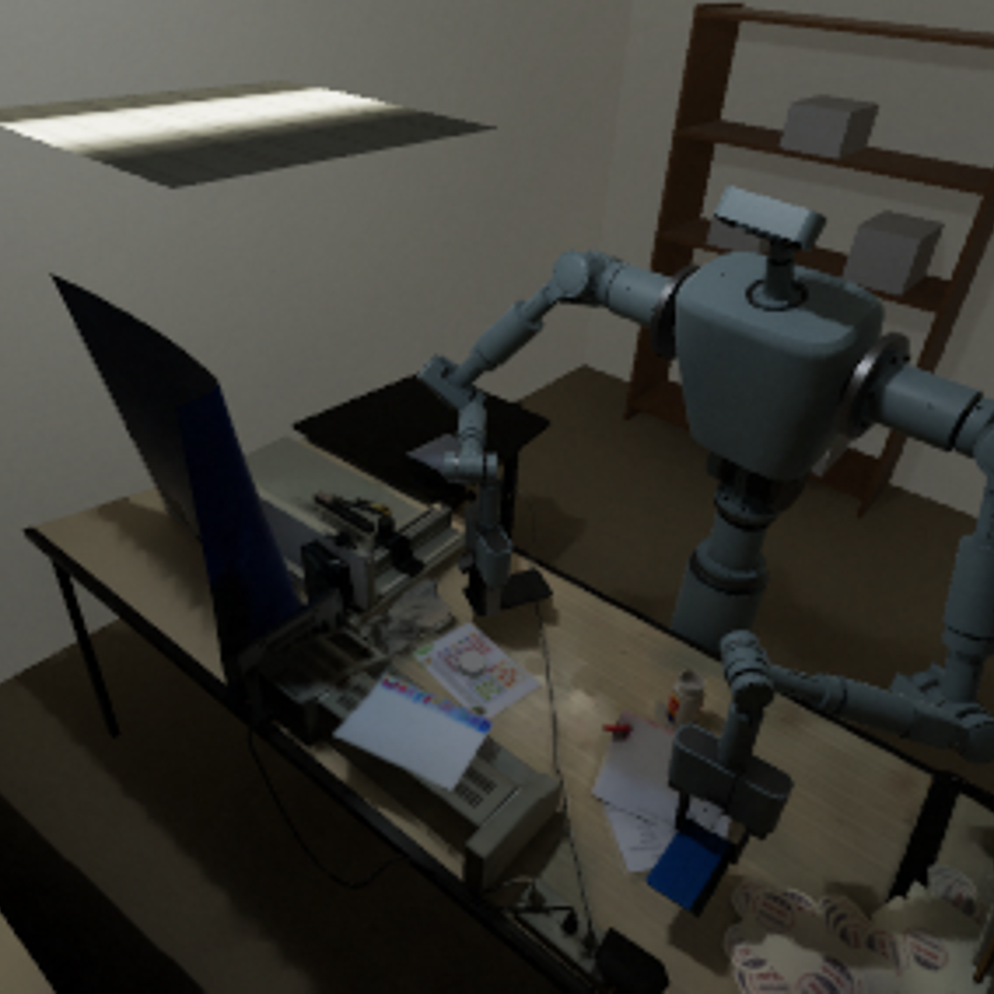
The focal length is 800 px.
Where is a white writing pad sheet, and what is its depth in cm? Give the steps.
Pixel: (432, 750)
Edges: (359, 703), (472, 756)
Apparent size = √((472 − 359)² + (756 − 703)²) = 125 px
True size ≈ 21.0 cm
Distance = focal length × true size / apparent size = 800 × 21.0 / 125 = 134.4 cm
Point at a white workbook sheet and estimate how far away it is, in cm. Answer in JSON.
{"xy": [498, 698], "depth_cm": 149.2}
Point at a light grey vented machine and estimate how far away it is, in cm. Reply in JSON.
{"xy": [344, 673], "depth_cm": 138.2}
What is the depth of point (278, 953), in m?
1.780
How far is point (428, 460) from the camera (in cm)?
203.4
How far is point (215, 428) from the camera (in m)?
1.158
